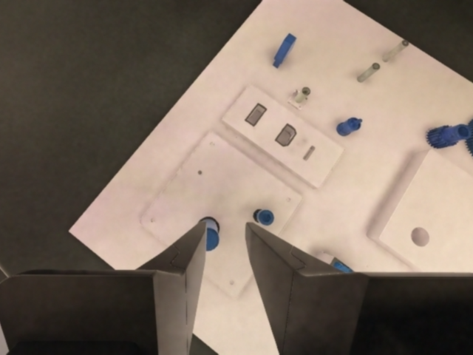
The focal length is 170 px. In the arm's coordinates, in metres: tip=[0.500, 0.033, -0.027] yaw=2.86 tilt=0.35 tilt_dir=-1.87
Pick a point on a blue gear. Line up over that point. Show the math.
Blue gear: at (457, 132)
Going straight down, the gripper lands at: (220, 220)
Gap right in the image: about 0.223 m
Gap up in the image: about 0.084 m
Image right, in the arm's axes = (cos(yaw), sin(yaw)) = (cos(2.86), sin(2.86)) = (-0.961, 0.278)
Image up, in the arm's axes = (-sin(yaw), cos(yaw)) = (-0.278, -0.961)
Move = gap right * image right + gap up * image up = 0.223 * (-0.961, 0.278) + 0.084 * (-0.278, -0.961) = (-0.238, -0.019) m
Target = tip + move = (0.500, 0.033) + (-0.238, -0.019) = (0.262, 0.014) m
Distance to move = sqrt((-0.238)^2 + (-0.019)^2) = 0.239 m
Already lined up (within 0.02 m)? 0.239 >= 0.02, so no
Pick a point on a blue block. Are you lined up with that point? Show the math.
Blue block: at (278, 57)
Going straight down, the gripper lands at: (220, 220)
Gap right in the image: about 0.059 m
Gap up in the image: about 0.164 m
Image right, in the arm's axes = (cos(yaw), sin(yaw)) = (cos(2.86), sin(2.86)) = (-0.961, 0.278)
Image up, in the arm's axes = (-sin(yaw), cos(yaw)) = (-0.278, -0.961)
Move = gap right * image right + gap up * image up = 0.059 * (-0.961, 0.278) + 0.164 * (-0.278, -0.961) = (-0.102, -0.141) m
Target = tip + move = (0.500, 0.033) + (-0.102, -0.141) = (0.398, -0.108) m
Distance to move = sqrt((-0.102)^2 + (-0.141)^2) = 0.174 m
Lined up (within 0.02 m)? 0.174 >= 0.02, so no
